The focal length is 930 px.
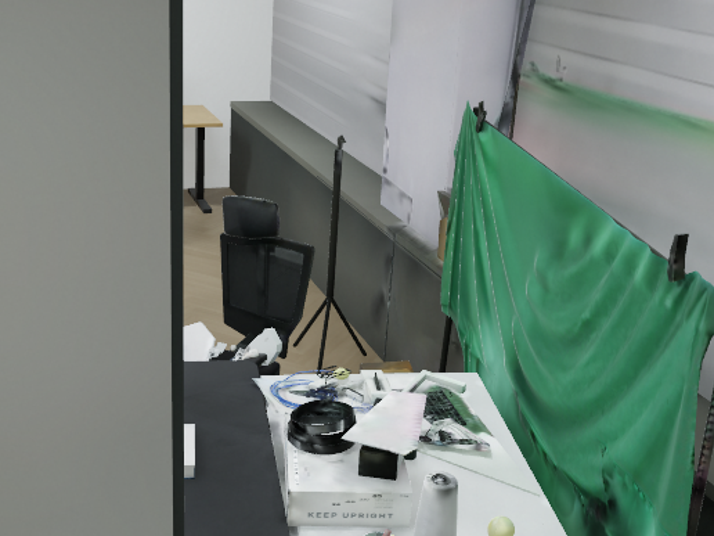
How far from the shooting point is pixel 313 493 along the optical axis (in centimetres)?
247.0

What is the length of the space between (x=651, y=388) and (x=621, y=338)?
20.5 cm

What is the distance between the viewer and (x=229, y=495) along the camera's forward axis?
8.431 feet

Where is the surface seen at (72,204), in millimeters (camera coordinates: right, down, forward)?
(-296, -66, 959)

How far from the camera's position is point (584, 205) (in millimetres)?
2736

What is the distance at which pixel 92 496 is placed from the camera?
108.9cm

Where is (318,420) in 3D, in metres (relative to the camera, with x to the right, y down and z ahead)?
(-0.115, 0.458, 2.794)

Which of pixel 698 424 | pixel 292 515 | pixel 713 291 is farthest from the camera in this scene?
pixel 698 424

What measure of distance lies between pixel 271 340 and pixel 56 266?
8.854 feet

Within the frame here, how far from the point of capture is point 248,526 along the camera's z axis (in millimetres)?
2443

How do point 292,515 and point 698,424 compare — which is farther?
point 698,424

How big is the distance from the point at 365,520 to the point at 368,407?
0.658 m

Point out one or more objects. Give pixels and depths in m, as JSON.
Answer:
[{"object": "tapered cylinder", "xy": [426, 531], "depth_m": 2.303}, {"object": "white cardboard box", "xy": [323, 490], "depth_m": 2.472}, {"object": "bottle", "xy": [496, 532], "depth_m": 2.293}, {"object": "black ring", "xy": [300, 439], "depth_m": 2.644}]

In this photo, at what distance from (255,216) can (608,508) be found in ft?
6.244

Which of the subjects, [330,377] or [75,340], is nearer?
[75,340]

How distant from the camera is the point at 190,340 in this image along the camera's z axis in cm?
377.7

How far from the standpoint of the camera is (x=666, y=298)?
7.377ft

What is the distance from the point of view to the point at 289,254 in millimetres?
3932
